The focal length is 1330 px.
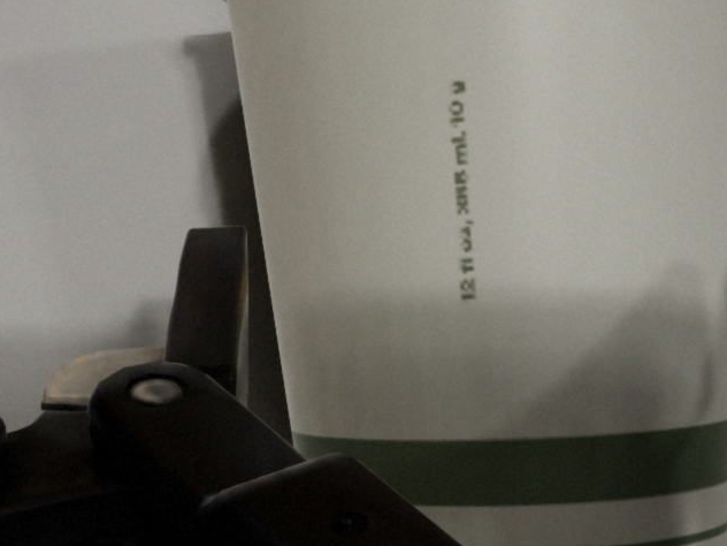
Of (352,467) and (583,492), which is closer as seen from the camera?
(352,467)

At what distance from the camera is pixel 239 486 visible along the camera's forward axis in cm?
9.9

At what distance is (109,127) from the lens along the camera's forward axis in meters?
0.255

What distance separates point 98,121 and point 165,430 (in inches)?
6.00

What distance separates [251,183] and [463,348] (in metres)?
0.086

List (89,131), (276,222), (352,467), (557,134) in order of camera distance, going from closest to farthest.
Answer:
1. (352,467)
2. (557,134)
3. (276,222)
4. (89,131)

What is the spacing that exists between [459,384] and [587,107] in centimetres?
4.0

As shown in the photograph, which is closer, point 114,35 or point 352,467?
point 352,467

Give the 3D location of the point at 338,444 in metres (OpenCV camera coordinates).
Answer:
(-0.004, 0.025, 0.193)

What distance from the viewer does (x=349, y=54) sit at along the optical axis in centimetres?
18.3

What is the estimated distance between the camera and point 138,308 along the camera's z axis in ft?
0.821

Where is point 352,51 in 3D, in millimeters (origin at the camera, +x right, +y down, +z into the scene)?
(-2, -30, 183)

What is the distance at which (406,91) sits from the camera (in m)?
0.179

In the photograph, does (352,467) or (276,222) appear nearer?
(352,467)

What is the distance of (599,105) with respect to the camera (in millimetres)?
178

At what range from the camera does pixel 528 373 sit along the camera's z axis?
179 millimetres

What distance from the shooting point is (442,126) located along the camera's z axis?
0.178 m

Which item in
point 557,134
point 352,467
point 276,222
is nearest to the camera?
point 352,467

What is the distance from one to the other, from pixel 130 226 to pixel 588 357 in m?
0.106

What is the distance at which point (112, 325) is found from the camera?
0.250 metres

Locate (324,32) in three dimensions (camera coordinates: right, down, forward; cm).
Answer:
(-0.5, -3.3, 18.5)

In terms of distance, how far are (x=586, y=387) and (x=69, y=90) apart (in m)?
0.126
